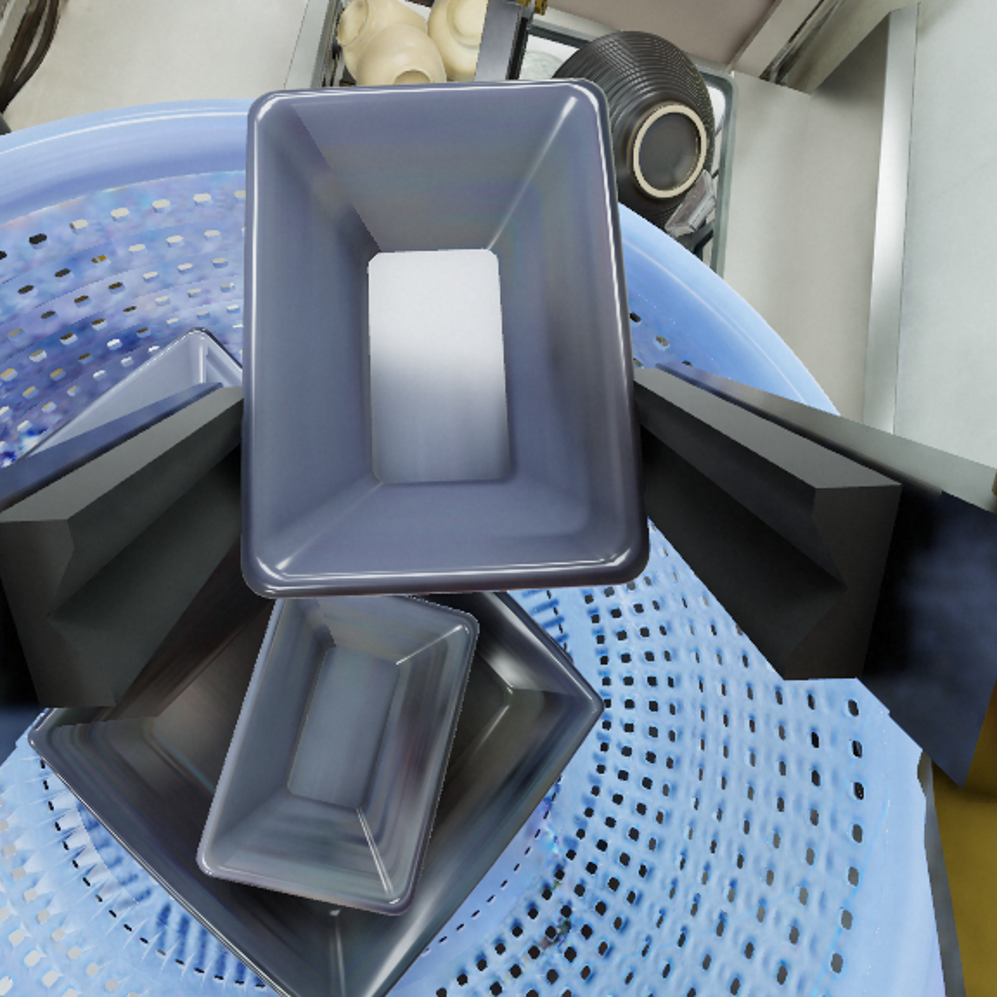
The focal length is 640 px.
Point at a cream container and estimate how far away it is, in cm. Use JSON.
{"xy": [357, 18], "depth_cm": 70.7}
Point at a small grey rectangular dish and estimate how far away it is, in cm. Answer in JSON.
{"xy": [303, 793], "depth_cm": 21.5}
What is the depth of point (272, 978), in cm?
21.1
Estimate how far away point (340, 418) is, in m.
0.12
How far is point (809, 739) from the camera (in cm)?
23.3
